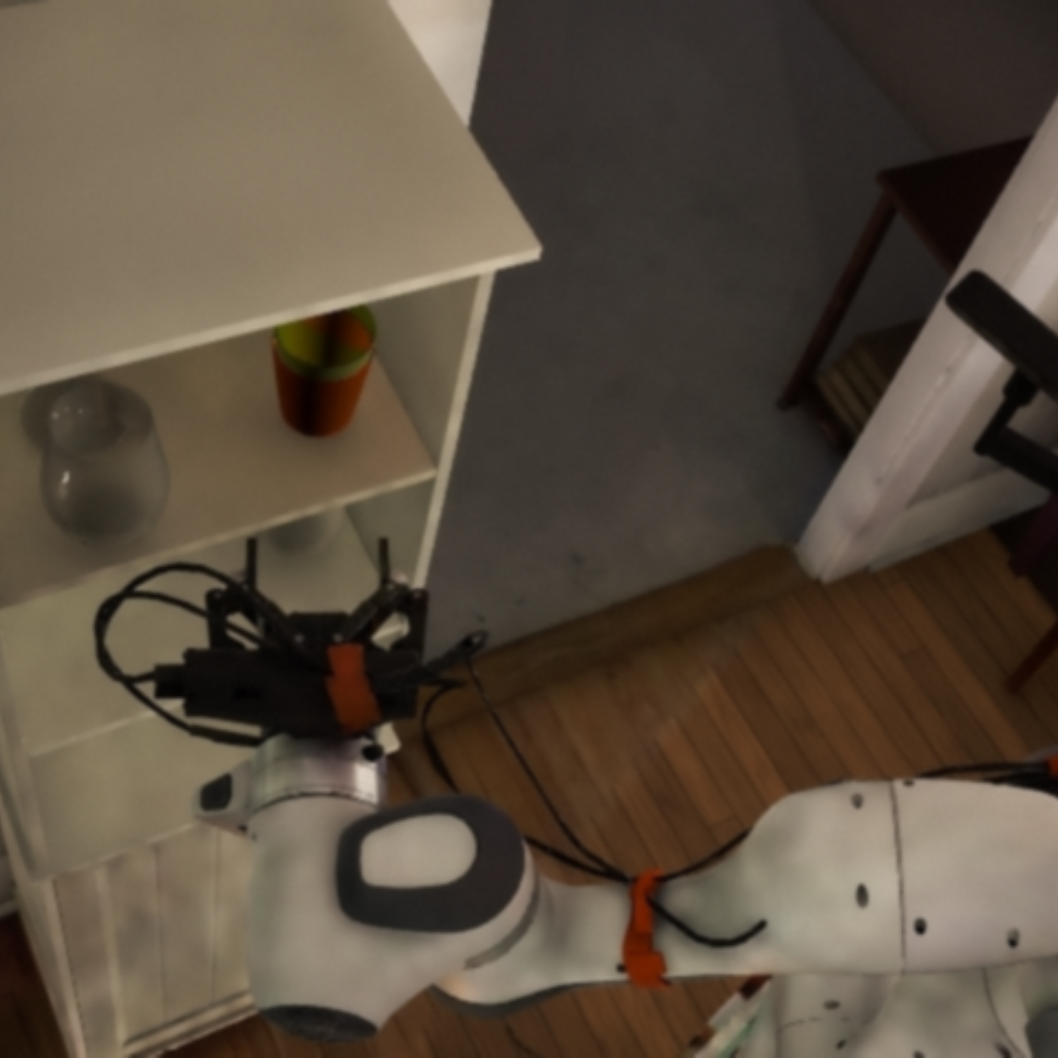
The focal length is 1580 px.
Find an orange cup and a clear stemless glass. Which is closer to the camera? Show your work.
Orange cup: pixel (318, 417), depth ≈ 121.0 cm
Clear stemless glass: pixel (109, 497), depth ≈ 108.7 cm
Comparison: 108.7 < 121.0
Answer: clear stemless glass
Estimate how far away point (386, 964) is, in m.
0.908
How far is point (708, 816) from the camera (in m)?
2.622
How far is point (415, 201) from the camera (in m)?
1.038
